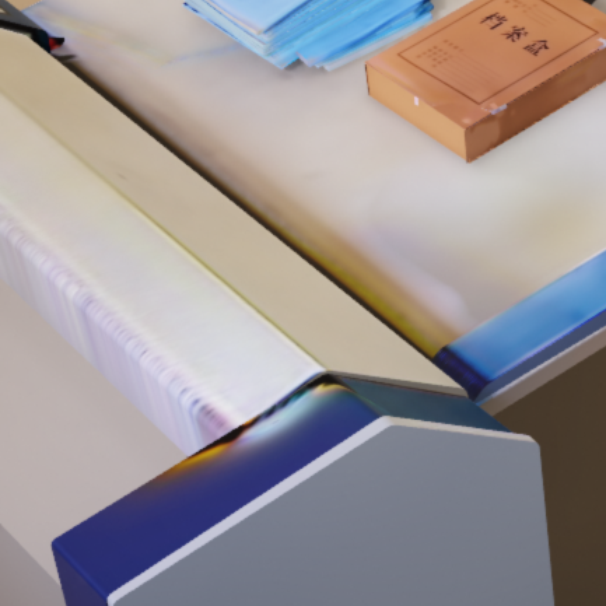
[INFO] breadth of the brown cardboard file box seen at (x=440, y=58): 0.32m.
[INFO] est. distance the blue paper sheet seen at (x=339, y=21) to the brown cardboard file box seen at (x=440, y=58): 0.21m.
